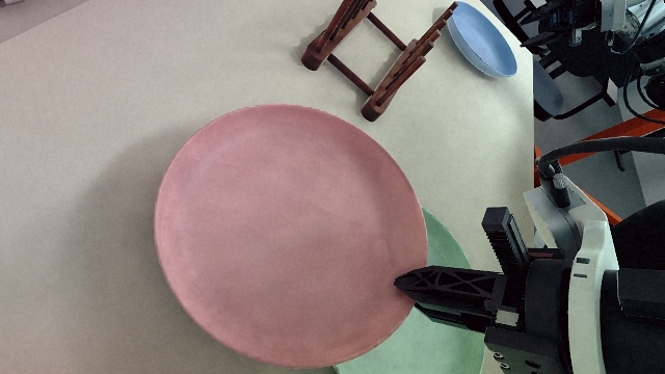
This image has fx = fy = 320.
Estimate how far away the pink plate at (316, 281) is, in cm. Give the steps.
Actual size: about 18.8 cm
Opposite edges: (191, 137), (390, 336)
Size in the image = sqrt((390 - 191)^2 + (336 - 137)^2) = 281 px
Distance = focal length * actual size / size in the image = 320 * 18.8 / 281 = 21.4 cm
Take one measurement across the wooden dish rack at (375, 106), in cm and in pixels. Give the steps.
Actual size: about 10.3 cm
Opposite edges: (340, 3), (419, 67)
Size in the image = sqrt((419 - 340)^2 + (67 - 3)^2) = 102 px
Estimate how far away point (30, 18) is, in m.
0.246
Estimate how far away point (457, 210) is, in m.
0.410
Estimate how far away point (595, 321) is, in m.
0.126
